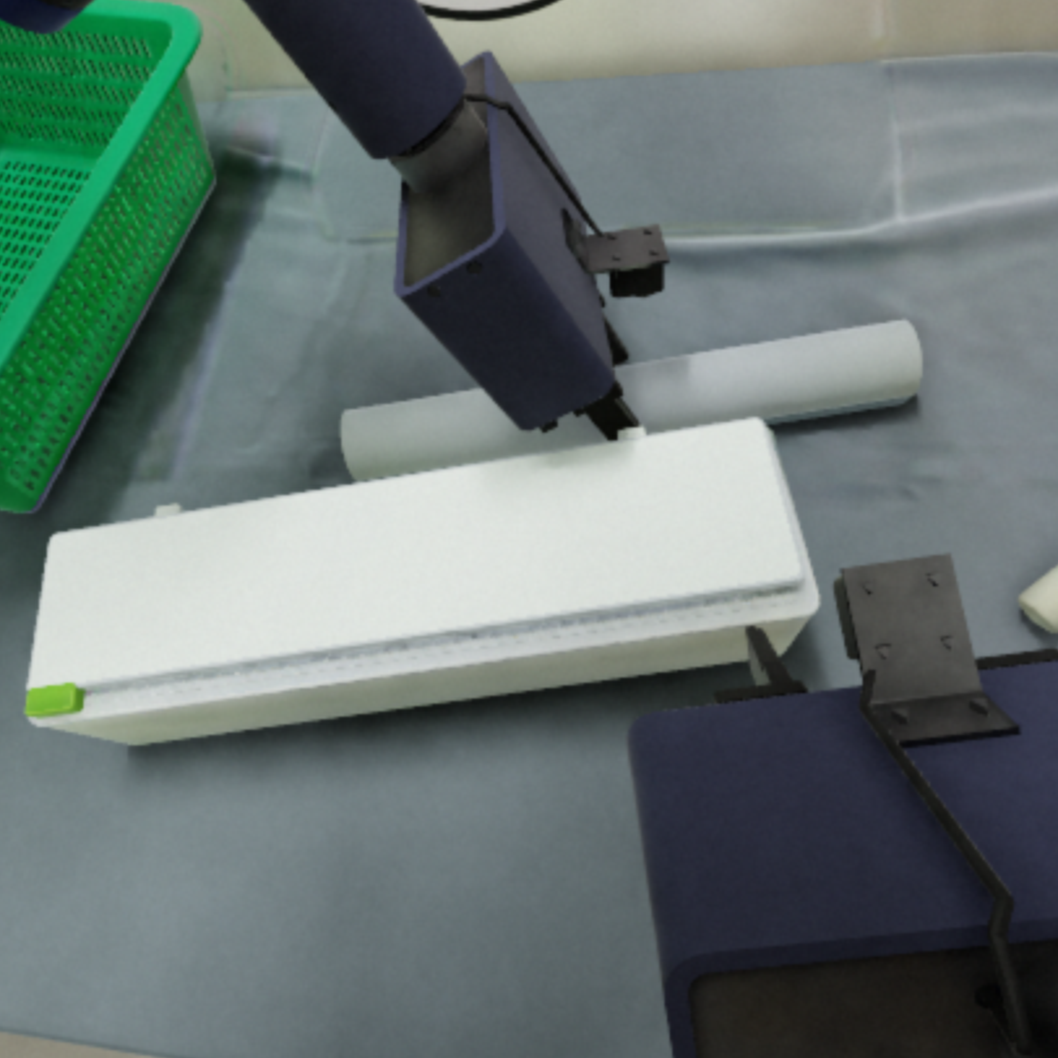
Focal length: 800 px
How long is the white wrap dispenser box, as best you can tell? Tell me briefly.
around 336 millimeters
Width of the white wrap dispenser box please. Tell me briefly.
It measures about 110 millimeters.
